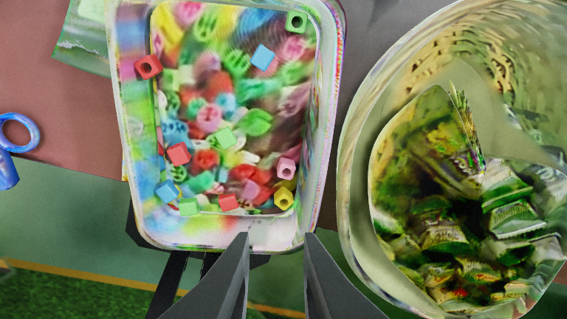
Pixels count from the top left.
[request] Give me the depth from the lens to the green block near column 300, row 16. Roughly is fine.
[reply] About 0.17 m.
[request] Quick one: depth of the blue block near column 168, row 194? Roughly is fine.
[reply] 0.21 m.
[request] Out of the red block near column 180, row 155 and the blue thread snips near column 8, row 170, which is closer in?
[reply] Should be the red block.
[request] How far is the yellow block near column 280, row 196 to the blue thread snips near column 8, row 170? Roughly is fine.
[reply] Estimated: 0.23 m.
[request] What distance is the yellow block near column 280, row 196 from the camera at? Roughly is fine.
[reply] About 0.22 m.
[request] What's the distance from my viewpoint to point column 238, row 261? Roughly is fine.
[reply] Depth: 0.08 m.
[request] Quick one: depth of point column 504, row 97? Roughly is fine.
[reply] It's about 0.26 m away.
